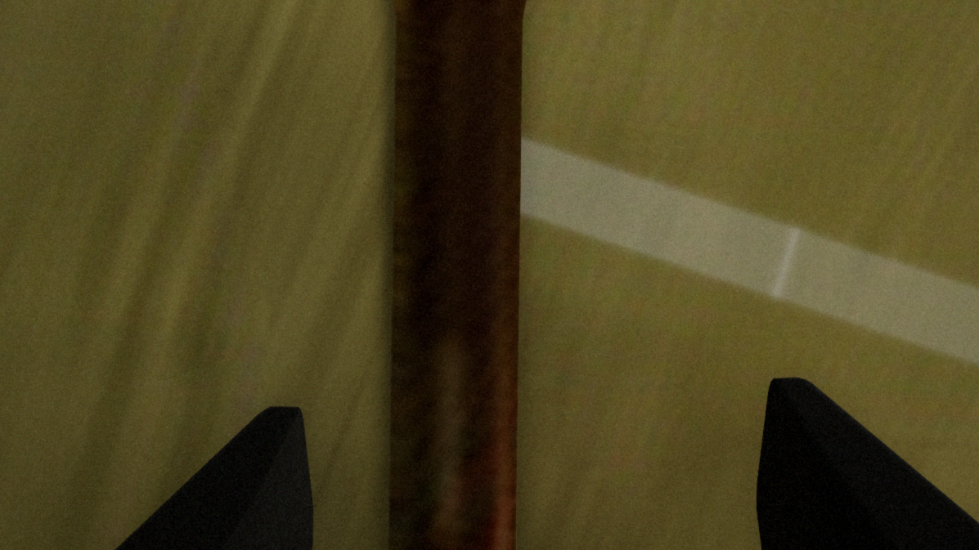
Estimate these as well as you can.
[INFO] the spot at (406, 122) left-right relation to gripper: Left.
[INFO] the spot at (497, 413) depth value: 5 inches.
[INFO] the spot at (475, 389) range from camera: 5 inches.
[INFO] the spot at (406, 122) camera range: 5 inches.
